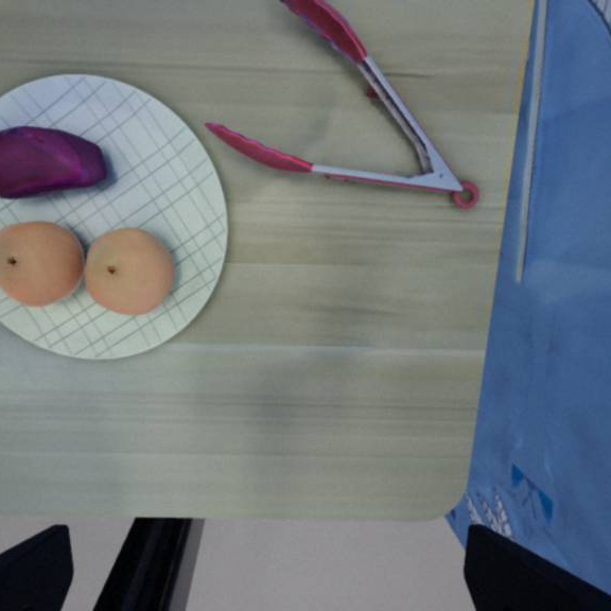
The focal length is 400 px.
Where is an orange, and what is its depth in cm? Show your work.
Pixel: (119, 271)
Edges: (129, 227), (129, 315)
Span in the image = 315 - 227 = 88 px
Real span ~ 7.4 cm
Depth = focal length * real span / span in the image = 400 * 7.4 / 88 = 33.6 cm
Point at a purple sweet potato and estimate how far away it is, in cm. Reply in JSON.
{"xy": [63, 168], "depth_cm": 31.6}
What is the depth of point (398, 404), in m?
0.408
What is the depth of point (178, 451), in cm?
41.5
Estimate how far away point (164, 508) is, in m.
0.428
